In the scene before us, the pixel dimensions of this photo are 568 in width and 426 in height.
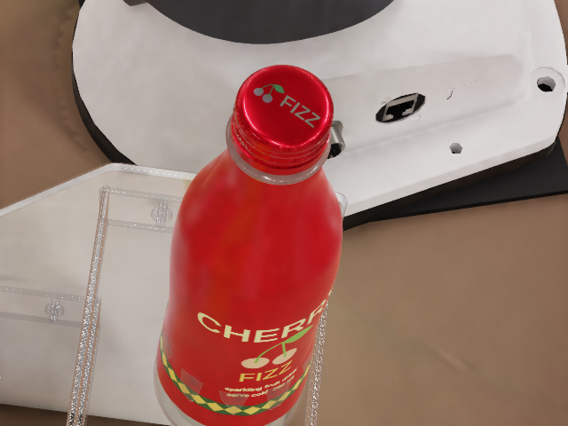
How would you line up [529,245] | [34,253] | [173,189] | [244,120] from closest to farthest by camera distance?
[244,120]
[173,189]
[34,253]
[529,245]

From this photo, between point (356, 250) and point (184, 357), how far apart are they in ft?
0.998

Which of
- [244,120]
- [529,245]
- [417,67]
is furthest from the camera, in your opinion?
[529,245]

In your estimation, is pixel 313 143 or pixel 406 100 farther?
pixel 406 100

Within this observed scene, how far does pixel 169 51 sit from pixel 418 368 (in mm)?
177

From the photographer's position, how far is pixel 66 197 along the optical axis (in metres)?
0.780

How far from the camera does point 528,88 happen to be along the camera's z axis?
40.30 inches

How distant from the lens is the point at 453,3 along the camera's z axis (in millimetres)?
949

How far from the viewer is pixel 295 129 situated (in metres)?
0.595

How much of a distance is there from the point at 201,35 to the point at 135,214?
146mm

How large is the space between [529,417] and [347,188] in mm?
127

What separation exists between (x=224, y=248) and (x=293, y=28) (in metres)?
0.274

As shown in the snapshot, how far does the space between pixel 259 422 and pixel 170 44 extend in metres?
0.241

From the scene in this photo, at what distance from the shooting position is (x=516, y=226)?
101.5 centimetres

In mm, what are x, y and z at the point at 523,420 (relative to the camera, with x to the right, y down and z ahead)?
(103, 89, 971)

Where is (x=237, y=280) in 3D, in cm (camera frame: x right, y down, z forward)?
(-1.3, 1.9, 64.4)

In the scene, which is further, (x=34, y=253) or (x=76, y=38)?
(x=76, y=38)

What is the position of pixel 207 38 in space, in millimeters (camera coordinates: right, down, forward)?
(-31, -70, 912)

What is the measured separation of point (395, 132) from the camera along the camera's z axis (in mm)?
998

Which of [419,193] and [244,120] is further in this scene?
[419,193]

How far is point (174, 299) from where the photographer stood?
68.4 cm

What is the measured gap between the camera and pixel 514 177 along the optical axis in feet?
3.356

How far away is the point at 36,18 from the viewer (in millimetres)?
1041
